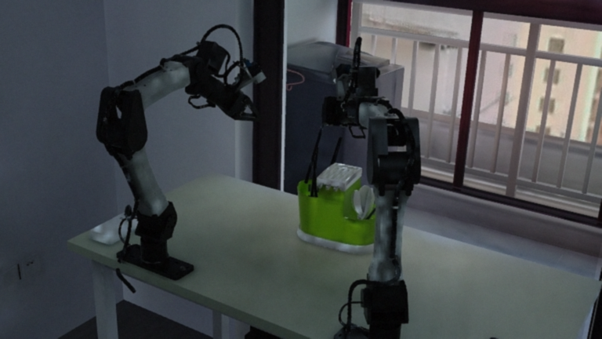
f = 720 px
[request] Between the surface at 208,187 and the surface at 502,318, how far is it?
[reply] around 101cm
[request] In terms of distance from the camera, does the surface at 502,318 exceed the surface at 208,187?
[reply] no
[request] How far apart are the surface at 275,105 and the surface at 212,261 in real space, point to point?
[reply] around 75cm
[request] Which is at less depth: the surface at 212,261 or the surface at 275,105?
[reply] the surface at 212,261
